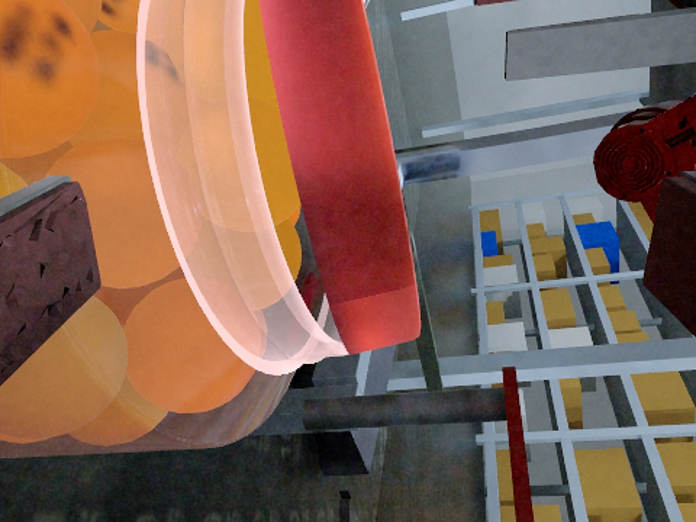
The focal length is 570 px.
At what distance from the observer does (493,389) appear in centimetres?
34.2

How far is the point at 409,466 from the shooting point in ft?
4.400

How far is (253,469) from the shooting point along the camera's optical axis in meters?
0.562

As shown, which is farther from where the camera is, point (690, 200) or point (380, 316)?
point (380, 316)

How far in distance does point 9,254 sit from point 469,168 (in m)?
0.860

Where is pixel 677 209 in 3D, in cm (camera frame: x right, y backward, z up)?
(5.1, -8.6, 0.8)

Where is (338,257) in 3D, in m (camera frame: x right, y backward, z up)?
(-0.002, -0.124, 0.001)

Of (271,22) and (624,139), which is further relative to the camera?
(624,139)

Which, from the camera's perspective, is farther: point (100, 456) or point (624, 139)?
point (624, 139)

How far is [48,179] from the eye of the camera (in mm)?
94

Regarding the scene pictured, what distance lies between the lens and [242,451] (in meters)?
0.547

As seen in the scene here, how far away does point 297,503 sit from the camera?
0.658 m

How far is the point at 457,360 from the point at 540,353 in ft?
0.523

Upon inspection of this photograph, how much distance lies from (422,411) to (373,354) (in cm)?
46.7

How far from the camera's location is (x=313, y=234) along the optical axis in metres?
0.121

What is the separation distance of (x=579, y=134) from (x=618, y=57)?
648 millimetres

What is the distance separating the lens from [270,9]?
0.385 feet
